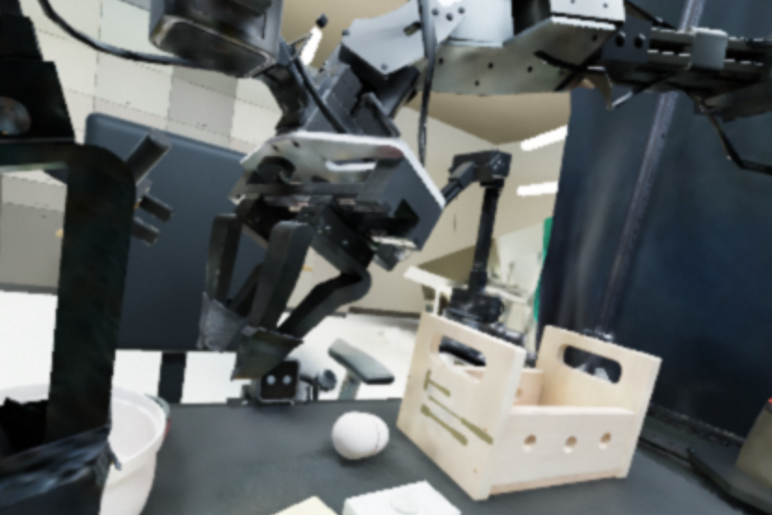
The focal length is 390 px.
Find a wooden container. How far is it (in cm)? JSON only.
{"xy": [551, 430], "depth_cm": 33.6}
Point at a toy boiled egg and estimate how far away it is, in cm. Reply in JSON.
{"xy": [348, 435], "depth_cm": 32.7}
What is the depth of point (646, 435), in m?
0.490
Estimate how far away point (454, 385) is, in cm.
34.8
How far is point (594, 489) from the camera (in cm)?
36.8
